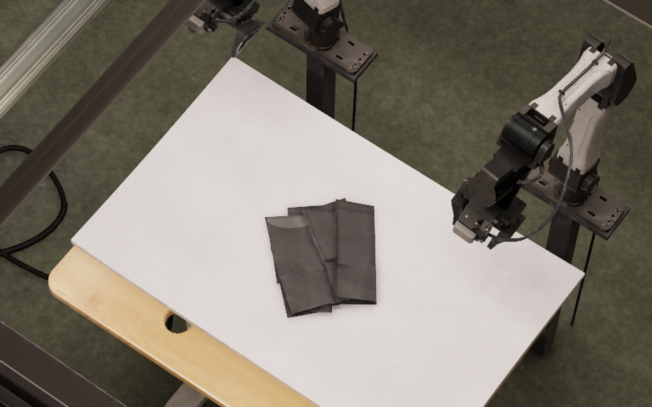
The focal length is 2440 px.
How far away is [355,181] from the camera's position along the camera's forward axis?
459.2 cm

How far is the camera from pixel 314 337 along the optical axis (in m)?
4.431

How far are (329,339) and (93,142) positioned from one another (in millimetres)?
1132

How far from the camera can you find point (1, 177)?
531.4 cm

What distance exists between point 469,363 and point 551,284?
224 mm

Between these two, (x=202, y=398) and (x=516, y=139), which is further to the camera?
(x=202, y=398)

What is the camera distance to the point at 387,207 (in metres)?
4.566

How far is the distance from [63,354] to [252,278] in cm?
76.5

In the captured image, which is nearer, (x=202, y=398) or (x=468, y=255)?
(x=468, y=255)

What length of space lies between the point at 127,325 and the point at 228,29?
48.67 inches

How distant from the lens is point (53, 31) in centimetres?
548.1

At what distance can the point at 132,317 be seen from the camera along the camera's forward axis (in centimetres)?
445.9

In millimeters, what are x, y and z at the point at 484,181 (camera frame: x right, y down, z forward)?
(264, -36, 4068)

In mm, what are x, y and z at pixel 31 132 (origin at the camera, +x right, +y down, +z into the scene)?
(-646, -156, 5371)

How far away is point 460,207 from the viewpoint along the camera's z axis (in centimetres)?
420.6

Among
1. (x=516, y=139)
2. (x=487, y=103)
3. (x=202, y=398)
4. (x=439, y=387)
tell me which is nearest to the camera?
(x=516, y=139)

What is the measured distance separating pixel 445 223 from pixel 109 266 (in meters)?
0.629

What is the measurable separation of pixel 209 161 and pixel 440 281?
0.498 m

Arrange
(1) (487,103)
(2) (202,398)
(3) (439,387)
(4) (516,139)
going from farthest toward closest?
(1) (487,103) > (2) (202,398) > (3) (439,387) > (4) (516,139)

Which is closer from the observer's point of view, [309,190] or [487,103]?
[309,190]

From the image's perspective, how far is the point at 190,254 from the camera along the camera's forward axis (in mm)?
4510

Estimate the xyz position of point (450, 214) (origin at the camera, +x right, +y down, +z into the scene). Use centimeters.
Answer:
(23.2, 2.1, 456.0)

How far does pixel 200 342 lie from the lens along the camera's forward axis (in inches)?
174.67
